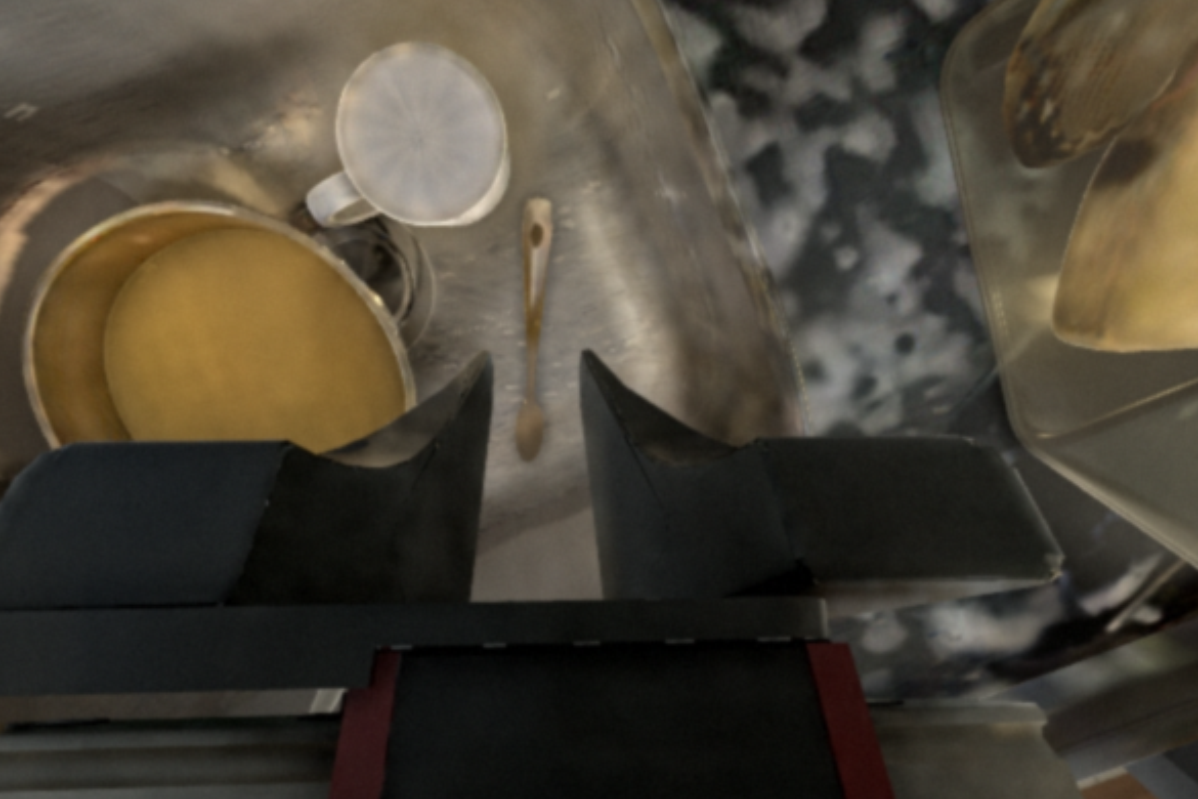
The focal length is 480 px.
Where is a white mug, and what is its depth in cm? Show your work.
Position in the image: (431, 156)
Endpoints: (336, 135), (505, 132)
Apparent span = sqrt((505 - 336)^2 + (135 - 132)^2) = 169 px
Actual span: about 8.2 cm
Distance from the camera = focal length * actual span / apparent span = 480 * 8.2 / 169 = 23.3 cm
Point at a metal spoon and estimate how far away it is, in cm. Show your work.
Position in the image: (541, 226)
Endpoints: (528, 462), (538, 198)
Apparent span = sqrt((538 - 528)^2 + (462 - 198)^2) = 264 px
Actual span: about 18.8 cm
Distance from the camera = focal length * actual span / apparent span = 480 * 18.8 / 264 = 34.2 cm
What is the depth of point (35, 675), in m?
0.03
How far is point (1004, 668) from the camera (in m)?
0.20
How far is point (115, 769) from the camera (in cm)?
3.1
